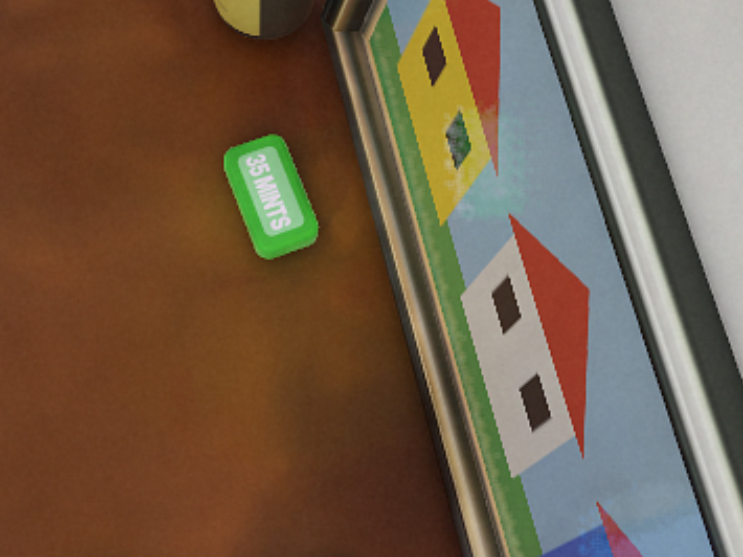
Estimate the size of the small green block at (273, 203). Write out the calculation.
True size ~ 8.1 cm
Edge pixels: (250, 142), (292, 251)
Size in the image = sqrt((292 - 250)**2 + (251 - 142)**2) = 117 px
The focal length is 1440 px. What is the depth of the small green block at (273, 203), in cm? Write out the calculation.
Depth = focal length * true size / size in the image = 1440 * 8.1 / 117 = 99.7 cm
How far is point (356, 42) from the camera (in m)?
1.023
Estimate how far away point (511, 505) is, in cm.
86.1
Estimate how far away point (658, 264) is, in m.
0.624
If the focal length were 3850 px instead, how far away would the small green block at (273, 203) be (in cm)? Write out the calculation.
Depth = focal length * true size / size in the image = 3850 * 8.1 / 117 = 266.5 cm
